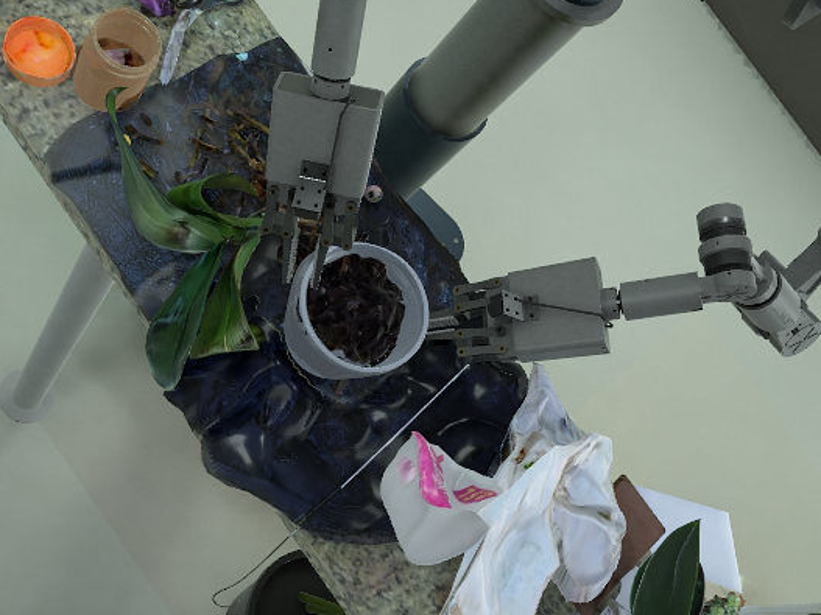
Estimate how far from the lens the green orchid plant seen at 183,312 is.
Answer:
112 cm
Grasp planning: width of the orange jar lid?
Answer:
8 cm
